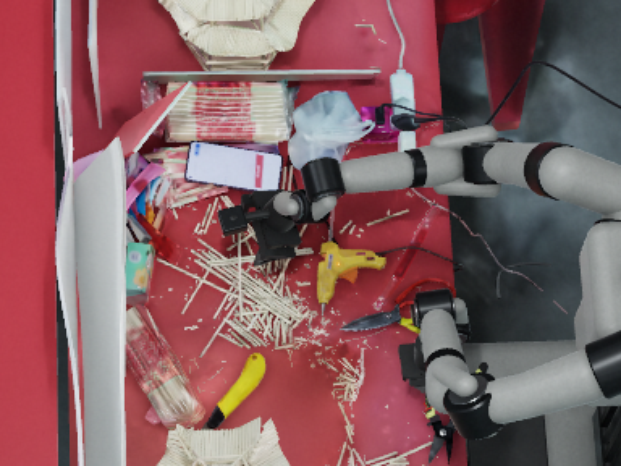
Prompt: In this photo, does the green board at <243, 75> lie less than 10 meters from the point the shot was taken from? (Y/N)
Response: Y

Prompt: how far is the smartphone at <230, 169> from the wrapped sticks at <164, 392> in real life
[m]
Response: approximately 0.42 meters

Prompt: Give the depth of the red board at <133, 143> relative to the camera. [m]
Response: approximately 4.09 meters

